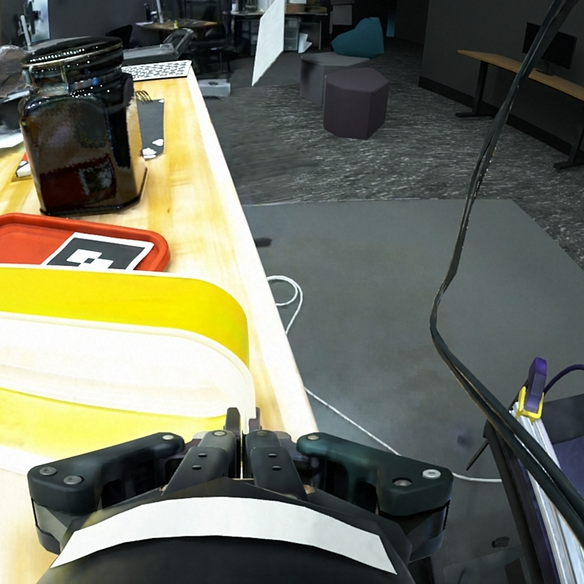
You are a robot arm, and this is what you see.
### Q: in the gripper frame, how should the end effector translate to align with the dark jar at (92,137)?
The end effector points straight at the dark jar at (92,137) after shifting 15.2cm left and 20.9cm up.

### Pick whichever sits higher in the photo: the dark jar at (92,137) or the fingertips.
In the photo, the dark jar at (92,137) appears higher than the fingertips.

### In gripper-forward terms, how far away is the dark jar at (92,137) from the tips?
The dark jar at (92,137) lies ahead of the gripper tips, along the gripper axis, by 18.1cm.

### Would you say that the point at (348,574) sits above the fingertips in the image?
No.

